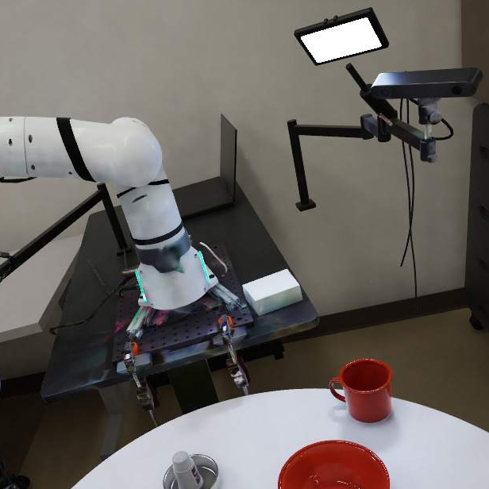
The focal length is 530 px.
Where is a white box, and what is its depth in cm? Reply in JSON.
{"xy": [277, 294], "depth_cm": 111.0}
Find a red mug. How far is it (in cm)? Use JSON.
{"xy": [375, 403], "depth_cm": 91.0}
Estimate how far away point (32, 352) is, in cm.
254.8
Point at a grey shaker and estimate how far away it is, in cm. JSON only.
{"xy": [183, 462], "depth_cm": 87.8}
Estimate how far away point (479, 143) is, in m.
1.780
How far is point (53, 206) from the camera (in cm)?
217.6
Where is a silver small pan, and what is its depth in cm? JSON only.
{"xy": [208, 463], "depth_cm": 93.9}
